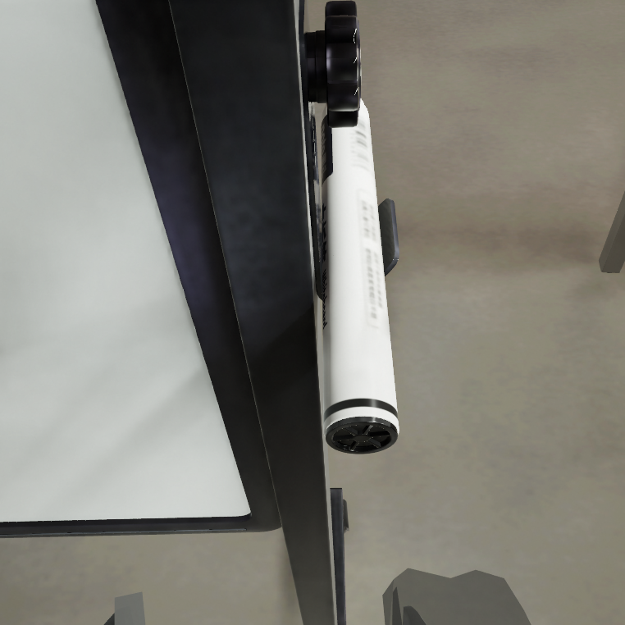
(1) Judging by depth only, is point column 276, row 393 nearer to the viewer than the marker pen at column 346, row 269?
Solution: Nope
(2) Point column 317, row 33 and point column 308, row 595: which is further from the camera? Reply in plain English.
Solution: Point column 308, row 595 is the more distant one.
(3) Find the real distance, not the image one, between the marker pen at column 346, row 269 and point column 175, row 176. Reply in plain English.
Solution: approx 0.044 m
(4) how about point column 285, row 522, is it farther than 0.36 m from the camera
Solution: Nope
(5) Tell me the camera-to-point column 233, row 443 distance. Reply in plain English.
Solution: I'd estimate 0.240 m.
